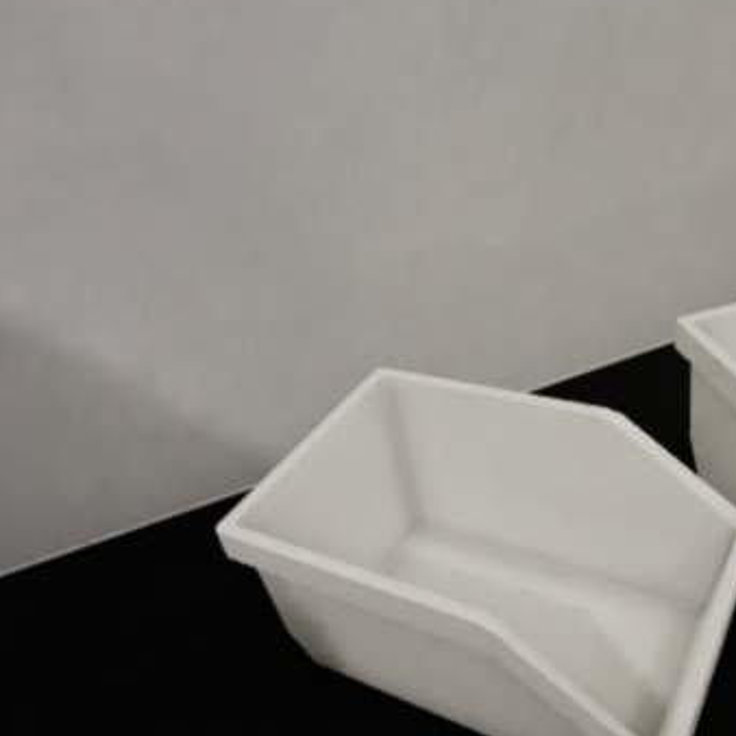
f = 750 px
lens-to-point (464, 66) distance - 482 mm
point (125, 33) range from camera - 425 mm
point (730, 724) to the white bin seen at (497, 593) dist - 143 mm
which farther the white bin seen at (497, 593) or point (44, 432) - point (44, 432)
